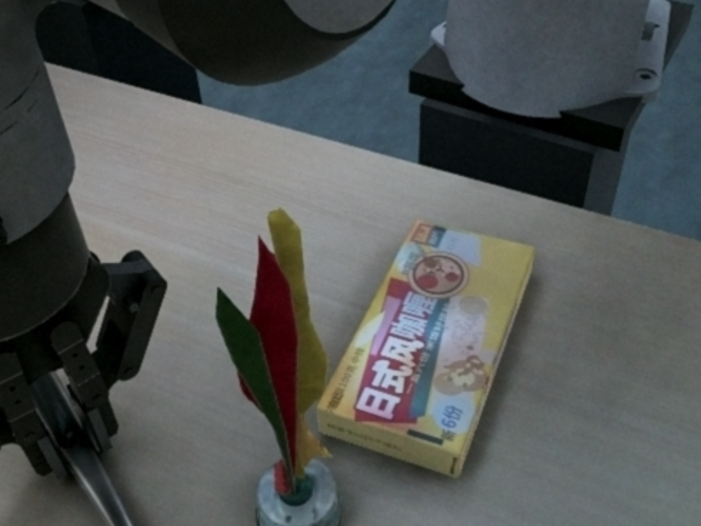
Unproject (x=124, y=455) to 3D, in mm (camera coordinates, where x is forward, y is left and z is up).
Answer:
(429, 116, -99)

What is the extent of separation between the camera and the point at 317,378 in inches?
13.27

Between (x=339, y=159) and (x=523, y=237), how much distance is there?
0.486 feet

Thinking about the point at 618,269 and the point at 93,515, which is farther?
the point at 618,269

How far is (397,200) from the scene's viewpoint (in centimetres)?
56.4

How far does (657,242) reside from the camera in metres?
0.53

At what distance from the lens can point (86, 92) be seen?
2.209ft

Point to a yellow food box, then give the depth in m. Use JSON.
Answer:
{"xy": [444, 362], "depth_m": 0.436}

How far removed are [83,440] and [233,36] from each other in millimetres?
277

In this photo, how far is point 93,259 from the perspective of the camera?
0.35 m

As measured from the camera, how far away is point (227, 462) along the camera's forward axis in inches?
16.71

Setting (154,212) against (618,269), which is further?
(154,212)

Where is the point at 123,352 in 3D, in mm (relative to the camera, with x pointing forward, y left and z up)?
(391, 107, -42)

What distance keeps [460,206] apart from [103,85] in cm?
32.3

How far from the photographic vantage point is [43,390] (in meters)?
0.44

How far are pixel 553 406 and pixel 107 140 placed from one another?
383 millimetres

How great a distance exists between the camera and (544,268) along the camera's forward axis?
515mm

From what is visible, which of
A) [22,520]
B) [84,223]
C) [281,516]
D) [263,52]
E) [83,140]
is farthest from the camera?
[83,140]
